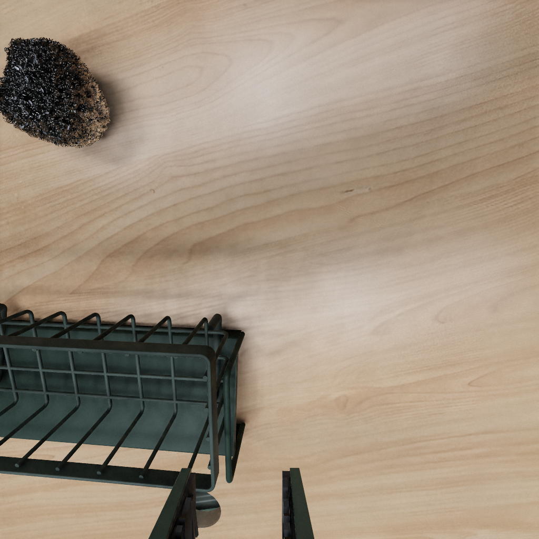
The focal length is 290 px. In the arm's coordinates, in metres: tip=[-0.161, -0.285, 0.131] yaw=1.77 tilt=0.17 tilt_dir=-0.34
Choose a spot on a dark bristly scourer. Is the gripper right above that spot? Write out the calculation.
Dark bristly scourer: at (60, 80)
Where the gripper would land: (268, 348)
Offset right in the image: about -0.114 m
Offset up in the image: about 0.189 m
Image right, in the arm's axes = (cos(yaw), sin(yaw)) = (cos(1.77), sin(1.77)) = (-0.198, 0.980)
Image up, in the arm's axes = (-sin(yaw), cos(yaw)) = (-0.980, -0.198)
Move = offset right * image right + offset up * image up = -0.114 * (-0.198, 0.980) + 0.189 * (-0.980, -0.198) = (-0.163, -0.149) m
Goal = tip + move = (-0.161, -0.285) + (-0.163, -0.149) = (-0.324, -0.434) m
Distance to move = sqrt((-0.163)^2 + (-0.149)^2) = 0.221 m
Lined up (within 0.02 m)? 0.221 >= 0.02, so no
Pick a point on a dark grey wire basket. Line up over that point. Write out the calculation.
Dark grey wire basket: at (207, 480)
Where the gripper would land: (268, 348)
Offset right in the image: about -0.029 m
Offset up in the image: about -0.040 m
Image right, in the arm's axes = (cos(yaw), sin(yaw)) = (cos(1.77), sin(1.77)) = (-0.198, 0.980)
Image up, in the arm's axes = (-sin(yaw), cos(yaw)) = (-0.980, -0.198)
Move = offset right * image right + offset up * image up = -0.029 * (-0.198, 0.980) + (-0.040) * (-0.980, -0.198) = (0.045, -0.021) m
Goal = tip + move = (-0.161, -0.285) + (0.045, -0.021) = (-0.116, -0.306) m
Distance to move = sqrt(0.045^2 + (-0.021)^2) = 0.050 m
Lined up before the move (within 0.02 m)? 0.050 >= 0.02, so no
